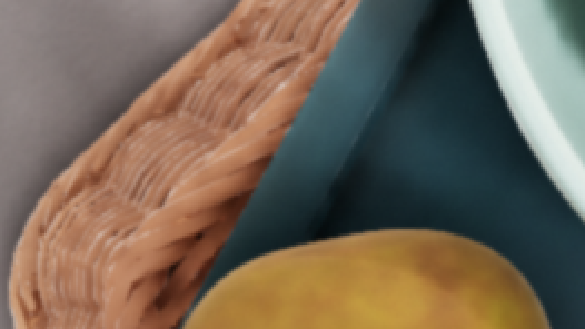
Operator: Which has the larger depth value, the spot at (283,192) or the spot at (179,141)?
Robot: spot at (179,141)
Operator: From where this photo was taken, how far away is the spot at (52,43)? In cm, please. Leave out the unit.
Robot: 23
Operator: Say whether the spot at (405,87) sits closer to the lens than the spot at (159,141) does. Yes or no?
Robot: Yes
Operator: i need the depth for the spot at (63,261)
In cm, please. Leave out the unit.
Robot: 19
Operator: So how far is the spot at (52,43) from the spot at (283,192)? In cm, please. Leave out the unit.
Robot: 11
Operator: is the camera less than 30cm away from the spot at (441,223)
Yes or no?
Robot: Yes
